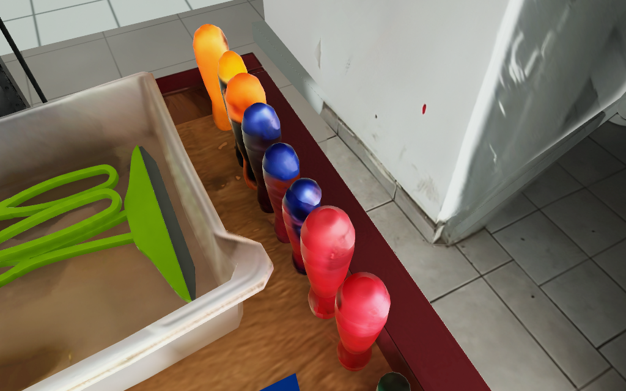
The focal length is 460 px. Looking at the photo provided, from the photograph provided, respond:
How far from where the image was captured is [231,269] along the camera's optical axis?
0.924ft

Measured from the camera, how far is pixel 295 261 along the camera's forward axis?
1.108 feet

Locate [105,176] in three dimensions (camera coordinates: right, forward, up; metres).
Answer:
(-0.184, 0.410, 0.017)

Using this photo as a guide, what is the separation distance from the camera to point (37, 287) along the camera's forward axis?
341mm

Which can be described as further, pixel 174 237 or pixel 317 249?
pixel 174 237

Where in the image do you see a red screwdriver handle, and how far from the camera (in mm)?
(360, 328), 241 mm

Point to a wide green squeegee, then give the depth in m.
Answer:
(158, 238), 0.359 m

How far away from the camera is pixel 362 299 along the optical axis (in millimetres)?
232

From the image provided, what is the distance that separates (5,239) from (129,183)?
100 millimetres

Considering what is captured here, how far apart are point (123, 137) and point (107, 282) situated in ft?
0.476

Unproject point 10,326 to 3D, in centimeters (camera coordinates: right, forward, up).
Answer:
(-21.1, 32.2, -9.1)

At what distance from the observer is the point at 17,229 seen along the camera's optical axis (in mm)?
359

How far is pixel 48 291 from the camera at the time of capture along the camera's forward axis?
1.111 ft

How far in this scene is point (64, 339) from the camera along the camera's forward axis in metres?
0.315

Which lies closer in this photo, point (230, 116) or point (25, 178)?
point (230, 116)

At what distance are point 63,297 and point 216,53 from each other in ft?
0.724

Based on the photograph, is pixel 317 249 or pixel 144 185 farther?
pixel 144 185

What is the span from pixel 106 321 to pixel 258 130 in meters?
0.171

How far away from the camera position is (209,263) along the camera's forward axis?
0.336 m
